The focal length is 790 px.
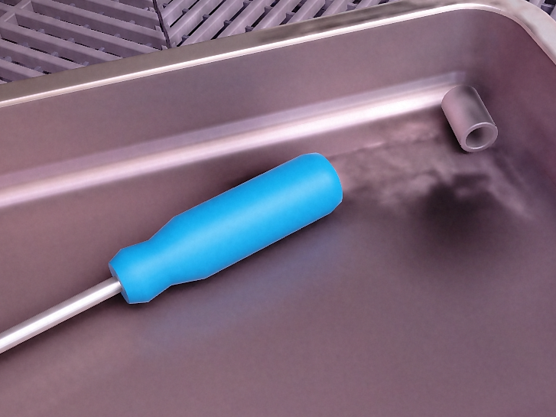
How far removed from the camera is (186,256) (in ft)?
0.896

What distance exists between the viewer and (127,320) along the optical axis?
28.0 centimetres

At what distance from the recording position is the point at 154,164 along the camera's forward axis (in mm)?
329

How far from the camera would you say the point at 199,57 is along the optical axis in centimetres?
31.2

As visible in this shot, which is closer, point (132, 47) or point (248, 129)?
point (248, 129)

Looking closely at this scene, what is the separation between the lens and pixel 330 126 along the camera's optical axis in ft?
1.117

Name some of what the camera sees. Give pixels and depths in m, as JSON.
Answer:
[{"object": "blue screwdriver", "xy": [264, 208], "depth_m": 0.283}, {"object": "hollow metal cylinder", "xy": [462, 116], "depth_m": 0.322}]

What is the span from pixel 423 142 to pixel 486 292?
80 millimetres

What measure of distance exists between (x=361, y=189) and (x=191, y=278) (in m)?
0.081

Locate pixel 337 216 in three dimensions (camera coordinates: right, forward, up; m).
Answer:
(0.023, 0.308, -0.003)

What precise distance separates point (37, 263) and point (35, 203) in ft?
0.103

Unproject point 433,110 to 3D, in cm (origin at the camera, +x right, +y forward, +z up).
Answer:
(6.8, 34.6, 4.3)

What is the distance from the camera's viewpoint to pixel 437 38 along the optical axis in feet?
1.098

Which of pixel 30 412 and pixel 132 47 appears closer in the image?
pixel 30 412

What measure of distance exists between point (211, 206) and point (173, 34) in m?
0.149

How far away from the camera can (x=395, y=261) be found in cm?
29.2

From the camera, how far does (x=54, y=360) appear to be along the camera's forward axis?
27.0 centimetres

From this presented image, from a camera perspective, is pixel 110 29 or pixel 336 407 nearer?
pixel 336 407
